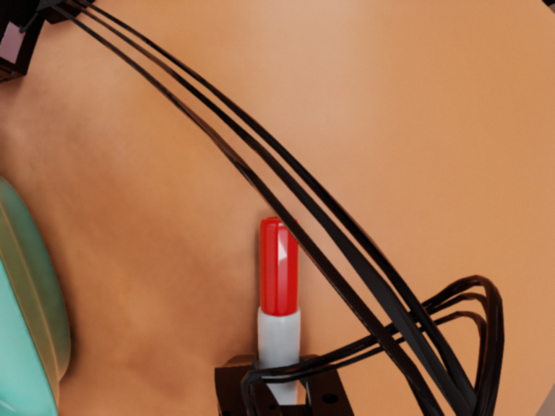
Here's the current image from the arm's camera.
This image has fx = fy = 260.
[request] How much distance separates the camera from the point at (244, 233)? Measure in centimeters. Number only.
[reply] 10.6
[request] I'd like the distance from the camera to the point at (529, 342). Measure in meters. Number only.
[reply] 0.141
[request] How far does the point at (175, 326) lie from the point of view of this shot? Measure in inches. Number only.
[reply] 4.2
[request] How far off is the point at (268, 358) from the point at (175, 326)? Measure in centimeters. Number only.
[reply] 4.5
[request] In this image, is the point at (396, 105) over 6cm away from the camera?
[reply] Yes
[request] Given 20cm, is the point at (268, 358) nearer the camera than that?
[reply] Yes
